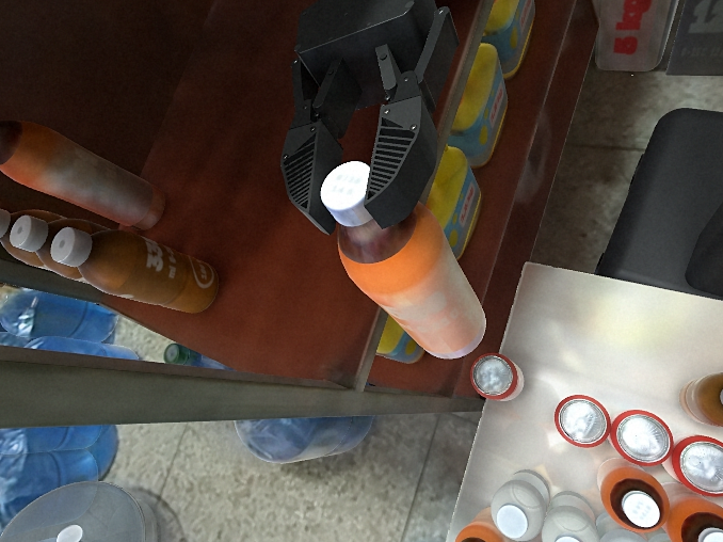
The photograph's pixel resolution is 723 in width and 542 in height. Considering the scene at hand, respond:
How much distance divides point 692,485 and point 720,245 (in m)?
0.383

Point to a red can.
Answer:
[500,371]

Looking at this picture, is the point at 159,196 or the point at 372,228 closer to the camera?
the point at 372,228

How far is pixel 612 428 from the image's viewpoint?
58.0 centimetres

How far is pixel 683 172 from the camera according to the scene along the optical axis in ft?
3.216

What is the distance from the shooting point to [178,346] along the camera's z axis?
1.136 metres

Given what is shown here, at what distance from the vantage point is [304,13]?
0.932ft

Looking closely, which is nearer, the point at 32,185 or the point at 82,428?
the point at 32,185

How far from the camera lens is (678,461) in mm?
540

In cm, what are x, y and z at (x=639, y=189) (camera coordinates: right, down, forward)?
(61.0, -18.0, 101.6)

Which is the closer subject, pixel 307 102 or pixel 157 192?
pixel 307 102

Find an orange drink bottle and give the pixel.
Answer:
[445,315]

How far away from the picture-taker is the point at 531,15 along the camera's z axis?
82.8 cm

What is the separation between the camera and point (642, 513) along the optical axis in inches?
17.95

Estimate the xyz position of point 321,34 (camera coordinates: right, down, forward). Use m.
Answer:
(-0.024, -0.139, 0.266)

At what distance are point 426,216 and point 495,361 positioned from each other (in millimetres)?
448

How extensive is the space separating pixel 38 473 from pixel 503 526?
1.713 meters

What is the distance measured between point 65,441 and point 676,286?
6.524 ft

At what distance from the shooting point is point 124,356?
174.6 centimetres
